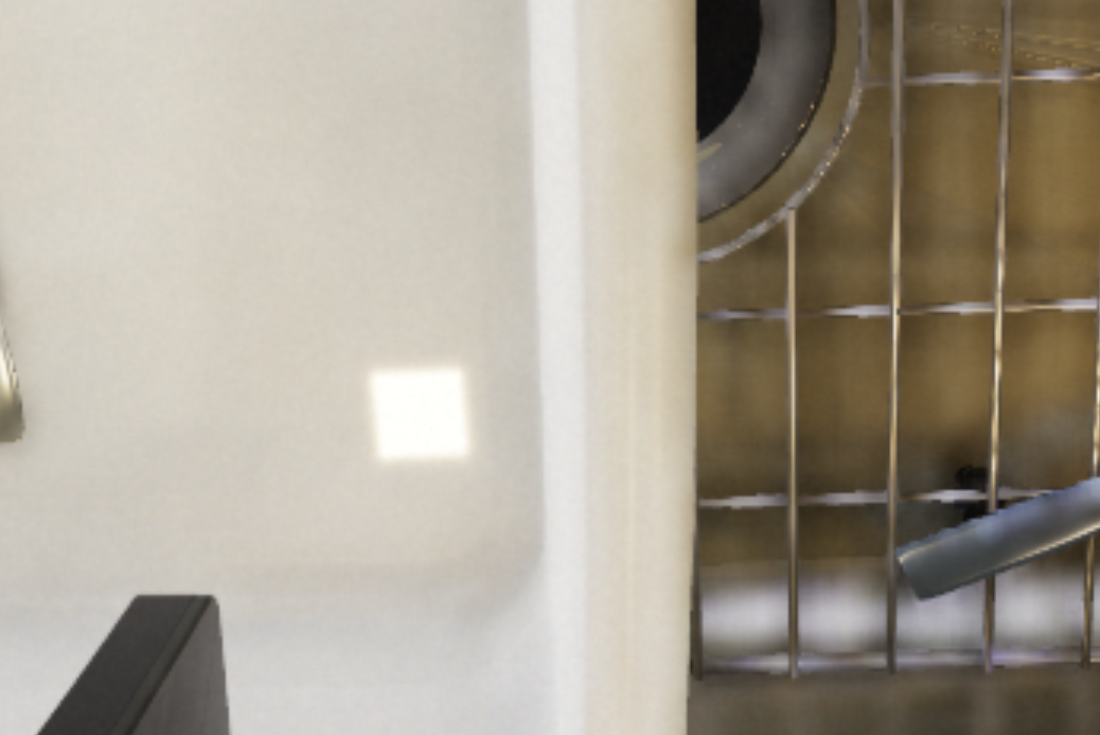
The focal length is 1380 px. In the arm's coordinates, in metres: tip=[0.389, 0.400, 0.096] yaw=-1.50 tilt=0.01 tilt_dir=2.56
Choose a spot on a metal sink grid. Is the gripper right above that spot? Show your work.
Metal sink grid: at (974, 491)
Going straight down, the gripper lands at: (686, 447)
Gap right in the picture ≈ 0.085 m
Gap up in the picture ≈ -0.088 m
Picture right, in the arm's axes = (cos(yaw), sin(yaw)) = (cos(-1.50), sin(-1.50)) = (0.071, -0.997)
Picture up, in the arm's axes = (-sin(yaw), cos(yaw)) = (0.997, 0.071)
Move = gap right * picture right + gap up * picture up = 0.085 * (0.071, -0.997) + (-0.088) * (0.997, 0.071) = (-0.082, -0.091) m
Goal = tip + move = (0.389, 0.400) + (-0.082, -0.091) = (0.307, 0.309) m
Length of the move = sqrt((-0.082)^2 + (-0.091)^2) = 0.122 m
Lined up (within 0.02 m)? 0.122 >= 0.02, so no
